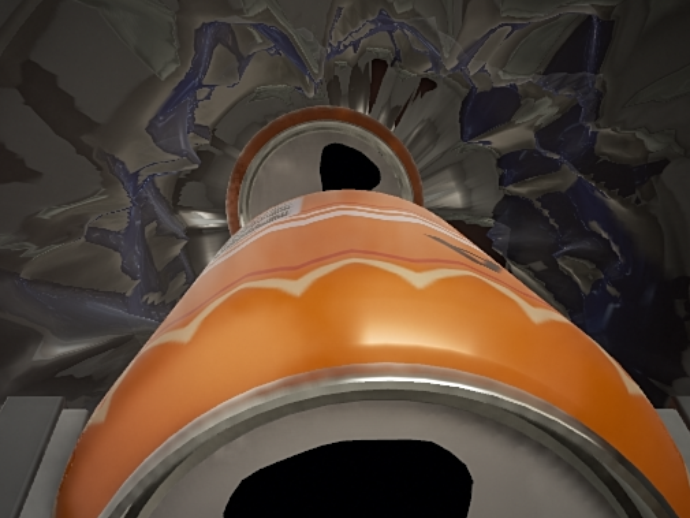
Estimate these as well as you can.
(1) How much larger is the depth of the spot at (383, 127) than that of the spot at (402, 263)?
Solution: 194 millimeters
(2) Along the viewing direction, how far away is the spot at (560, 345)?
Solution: 77 millimeters
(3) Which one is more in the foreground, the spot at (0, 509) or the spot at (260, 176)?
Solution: the spot at (0, 509)
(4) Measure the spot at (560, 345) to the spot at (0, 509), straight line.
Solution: 55 millimeters
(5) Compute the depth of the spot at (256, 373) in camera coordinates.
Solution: 71 millimeters
